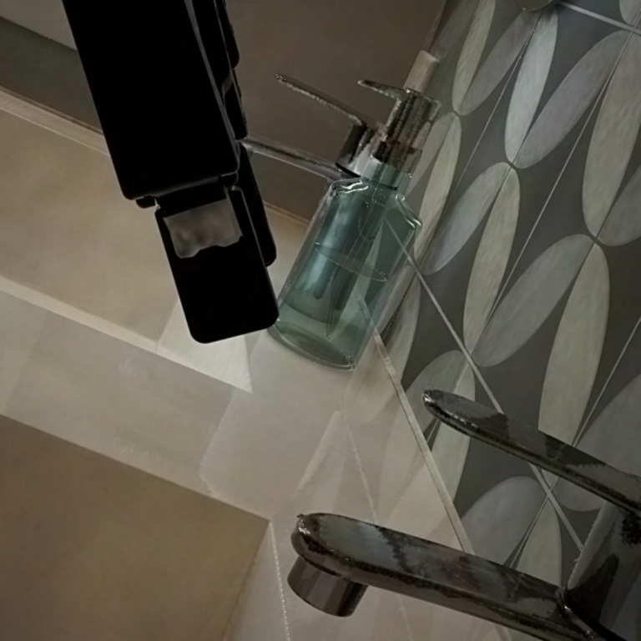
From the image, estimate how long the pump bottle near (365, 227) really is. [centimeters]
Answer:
14.2
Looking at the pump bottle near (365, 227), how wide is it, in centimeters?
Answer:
6.9
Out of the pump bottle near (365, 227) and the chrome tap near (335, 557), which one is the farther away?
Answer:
pump bottle
